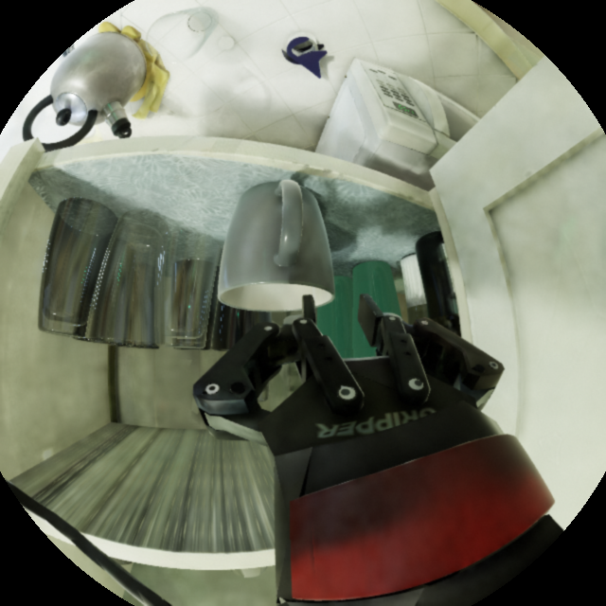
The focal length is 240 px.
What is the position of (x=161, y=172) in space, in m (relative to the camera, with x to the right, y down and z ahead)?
(-0.118, -0.109, 0.155)

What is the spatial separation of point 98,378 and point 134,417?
96mm

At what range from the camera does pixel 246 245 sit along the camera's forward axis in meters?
0.162

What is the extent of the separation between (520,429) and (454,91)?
0.612 meters

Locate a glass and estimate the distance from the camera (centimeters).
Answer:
(140, 244), 18.7 centimeters

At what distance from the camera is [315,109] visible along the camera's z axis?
408mm

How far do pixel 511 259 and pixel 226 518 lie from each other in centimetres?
28.9

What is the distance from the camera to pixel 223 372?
3.43 inches

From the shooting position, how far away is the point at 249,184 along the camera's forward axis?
0.188 metres

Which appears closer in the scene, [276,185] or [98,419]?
[276,185]

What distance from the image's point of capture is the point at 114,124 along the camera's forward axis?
0.226 m

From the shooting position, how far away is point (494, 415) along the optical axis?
0.395ft

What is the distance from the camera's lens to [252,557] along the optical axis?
9.1cm

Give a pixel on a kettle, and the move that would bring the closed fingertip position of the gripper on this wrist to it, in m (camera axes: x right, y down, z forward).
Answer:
[125,99], offset (-0.345, -0.370, 0.058)

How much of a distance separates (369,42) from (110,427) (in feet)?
2.671

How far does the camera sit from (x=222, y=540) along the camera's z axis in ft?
0.326

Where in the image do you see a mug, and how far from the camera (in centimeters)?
(263, 218), 16.7 centimeters

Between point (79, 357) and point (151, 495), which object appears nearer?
point (151, 495)

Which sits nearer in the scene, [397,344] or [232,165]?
[397,344]

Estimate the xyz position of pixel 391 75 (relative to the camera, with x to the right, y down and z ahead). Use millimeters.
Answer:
(155, -400, 262)
